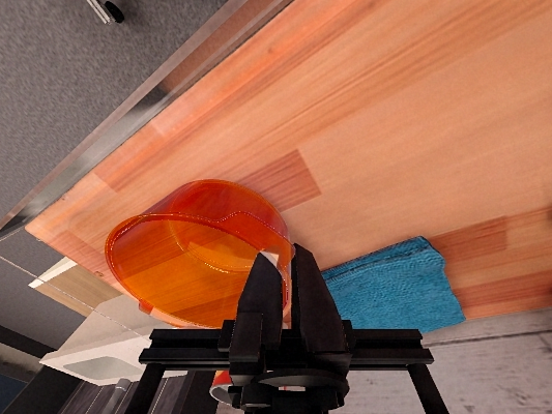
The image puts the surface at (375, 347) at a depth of 72mm.
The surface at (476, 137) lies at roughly 90mm from the camera.
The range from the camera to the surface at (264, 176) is 116mm.
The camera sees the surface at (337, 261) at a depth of 146mm.
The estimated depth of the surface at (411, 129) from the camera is 92mm.
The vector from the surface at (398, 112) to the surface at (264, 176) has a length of 72mm.
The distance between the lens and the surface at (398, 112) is 89mm.
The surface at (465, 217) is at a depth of 113mm.
